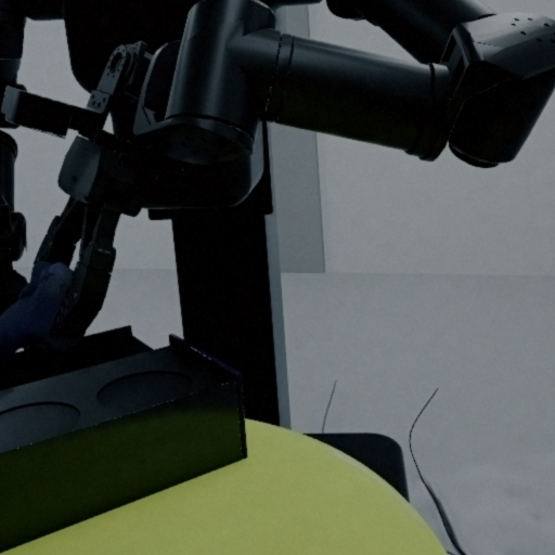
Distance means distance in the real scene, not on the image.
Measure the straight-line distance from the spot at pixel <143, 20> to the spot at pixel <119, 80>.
Somewhere around 23.8 cm.

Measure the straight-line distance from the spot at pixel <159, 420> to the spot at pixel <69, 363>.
Somewhere around 24.8 cm.

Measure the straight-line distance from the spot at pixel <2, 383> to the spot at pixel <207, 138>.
Somewhere around 38.2 cm.

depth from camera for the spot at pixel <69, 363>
77.7 cm, roughly.

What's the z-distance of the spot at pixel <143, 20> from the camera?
Close to 79.5 cm.

